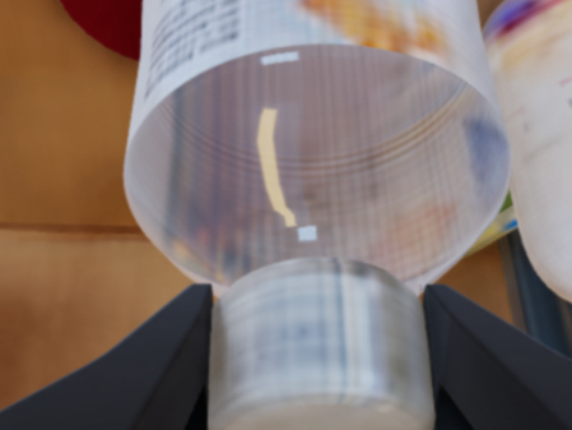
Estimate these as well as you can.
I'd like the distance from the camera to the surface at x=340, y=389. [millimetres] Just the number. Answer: 95
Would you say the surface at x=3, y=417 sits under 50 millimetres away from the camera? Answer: nope
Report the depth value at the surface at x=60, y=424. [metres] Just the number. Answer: 0.06
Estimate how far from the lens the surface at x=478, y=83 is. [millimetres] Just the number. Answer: 117
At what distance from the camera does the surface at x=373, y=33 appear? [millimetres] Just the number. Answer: 111
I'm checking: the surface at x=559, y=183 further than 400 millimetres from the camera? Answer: nope
